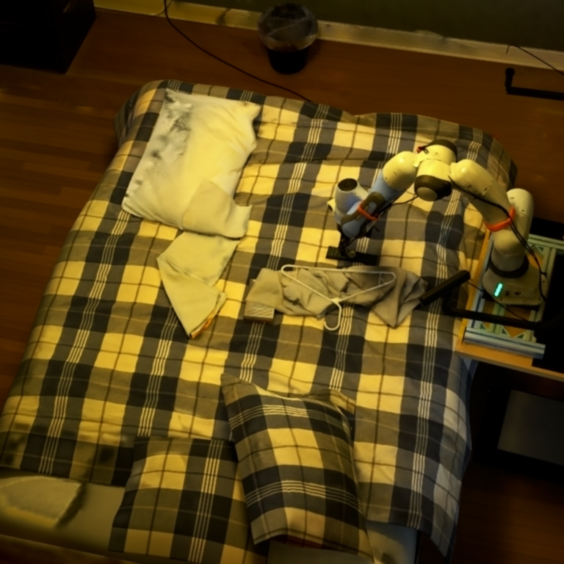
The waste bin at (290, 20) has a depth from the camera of 6.1 m.
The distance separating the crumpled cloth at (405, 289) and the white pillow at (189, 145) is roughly 1.0 m.
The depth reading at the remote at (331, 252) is 4.6 m.
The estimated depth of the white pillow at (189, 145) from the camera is 4.7 m.
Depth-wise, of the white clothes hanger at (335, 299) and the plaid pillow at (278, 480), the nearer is the plaid pillow.
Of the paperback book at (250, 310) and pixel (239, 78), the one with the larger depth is pixel (239, 78).
